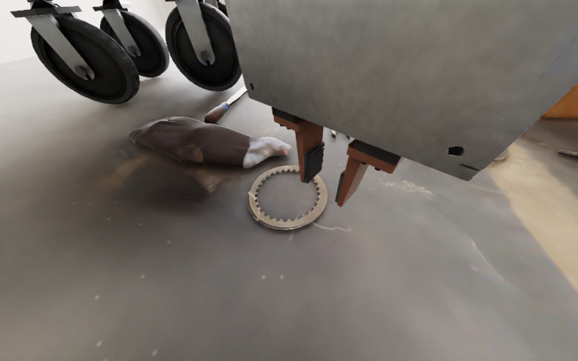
Can you tell how far the dark brown rag at pixel (208, 146) is from the camera? Roughly is fine.
Answer: ~29 cm
Can you tell how far the toothed clutch plate at pixel (311, 214) is from the camera? Roughly is fine.
Answer: ~21 cm
Can you tell how far the spot at (403, 133) is from the camera? Roughly is fine.
Answer: ~7 cm
Can you tell how far the spot at (78, 355) is from the camera? Roughly is fine.
Answer: ~14 cm
Can you tell how far the spot at (114, 95) is from the camera? Roughly is fine.
Answer: ~49 cm
